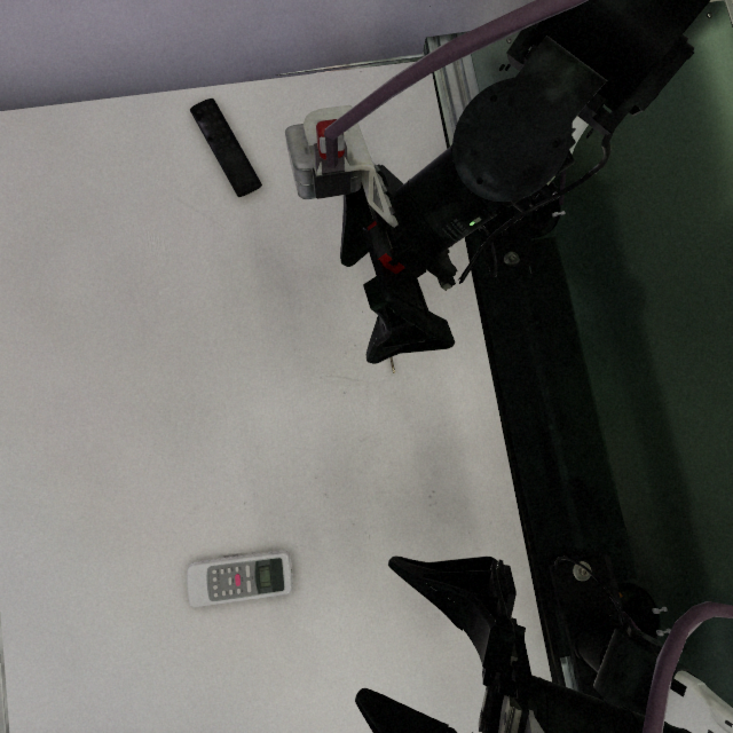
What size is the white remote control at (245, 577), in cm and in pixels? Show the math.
Physical size ~ 13.6 cm
Opposite edges: (186, 585), (291, 571)
Apparent size = sqrt((291 - 186)**2 + (585 - 571)**2) = 106 px
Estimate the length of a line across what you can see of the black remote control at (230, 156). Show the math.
Physical size ~ 15.4 cm
Opposite edges: (200, 102), (249, 189)
Apparent size = sqrt((249 - 200)**2 + (189 - 102)**2) = 100 px
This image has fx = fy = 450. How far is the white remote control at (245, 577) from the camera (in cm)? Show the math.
Distance = focal length * physical size / apparent size = 450 * 13.6 / 106 = 57.7 cm
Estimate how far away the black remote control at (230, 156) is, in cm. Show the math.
Distance = focal length * physical size / apparent size = 450 * 15.4 / 100 = 69.3 cm
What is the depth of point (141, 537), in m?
0.600
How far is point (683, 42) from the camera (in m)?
0.241
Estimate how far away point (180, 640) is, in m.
0.587
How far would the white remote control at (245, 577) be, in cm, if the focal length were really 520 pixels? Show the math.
Distance = focal length * physical size / apparent size = 520 * 13.6 / 106 = 66.7 cm
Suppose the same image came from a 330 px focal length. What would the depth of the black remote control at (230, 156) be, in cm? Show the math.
Distance = focal length * physical size / apparent size = 330 * 15.4 / 100 = 50.8 cm
